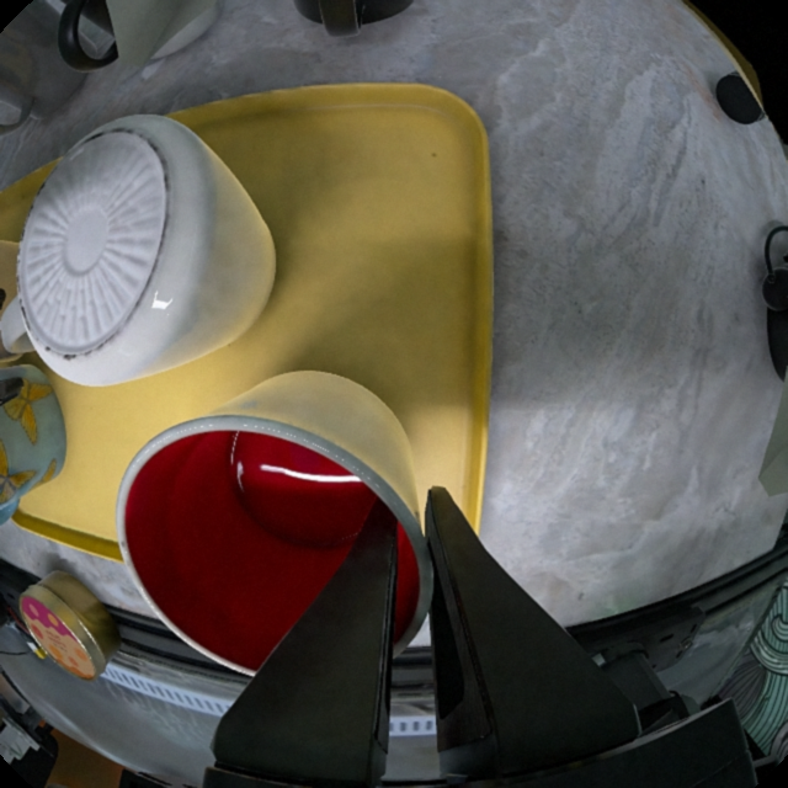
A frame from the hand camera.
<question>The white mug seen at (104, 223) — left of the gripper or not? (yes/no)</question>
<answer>yes</answer>
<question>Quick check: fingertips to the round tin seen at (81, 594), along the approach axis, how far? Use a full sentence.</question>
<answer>The approach depth from the fingertips to the round tin seen at (81, 594) is about 6 millimeters.</answer>
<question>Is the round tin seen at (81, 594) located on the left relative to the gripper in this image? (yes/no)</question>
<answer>yes</answer>
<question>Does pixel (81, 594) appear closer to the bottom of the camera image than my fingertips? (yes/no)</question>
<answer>Yes.</answer>
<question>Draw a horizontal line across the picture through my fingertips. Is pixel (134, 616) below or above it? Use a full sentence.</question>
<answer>In the picture, pixel (134, 616) is below the fingertips.</answer>
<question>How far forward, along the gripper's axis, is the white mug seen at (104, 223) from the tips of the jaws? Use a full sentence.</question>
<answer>The approach-axis offset between the TCP and the white mug seen at (104, 223) is 24 millimeters.</answer>
